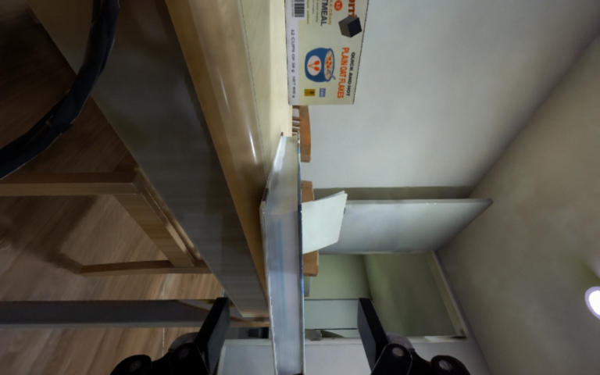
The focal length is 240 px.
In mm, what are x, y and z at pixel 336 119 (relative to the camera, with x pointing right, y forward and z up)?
(256, 1682, 477)

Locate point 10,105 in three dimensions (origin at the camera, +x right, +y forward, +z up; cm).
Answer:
(-79.9, 65.8, 22.7)

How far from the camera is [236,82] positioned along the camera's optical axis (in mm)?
123

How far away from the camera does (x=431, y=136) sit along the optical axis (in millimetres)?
1796

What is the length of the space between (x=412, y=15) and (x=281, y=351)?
157.6 cm

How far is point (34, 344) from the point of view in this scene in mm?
710

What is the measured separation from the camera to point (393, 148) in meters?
1.878

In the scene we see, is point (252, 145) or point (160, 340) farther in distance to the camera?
point (160, 340)

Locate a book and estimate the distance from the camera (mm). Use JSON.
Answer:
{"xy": [286, 185], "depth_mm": 203}

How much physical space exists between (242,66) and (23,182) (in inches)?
26.93

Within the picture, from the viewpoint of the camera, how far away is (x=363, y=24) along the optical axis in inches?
22.05

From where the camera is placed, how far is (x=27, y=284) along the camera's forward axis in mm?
694

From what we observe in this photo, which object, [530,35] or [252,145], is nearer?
[252,145]

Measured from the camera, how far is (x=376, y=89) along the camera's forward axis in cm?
152.4

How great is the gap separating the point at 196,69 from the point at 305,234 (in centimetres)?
57.0

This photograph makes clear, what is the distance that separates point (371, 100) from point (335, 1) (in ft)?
3.709

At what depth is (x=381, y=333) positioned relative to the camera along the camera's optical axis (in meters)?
0.121

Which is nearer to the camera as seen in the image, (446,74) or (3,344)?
(3,344)
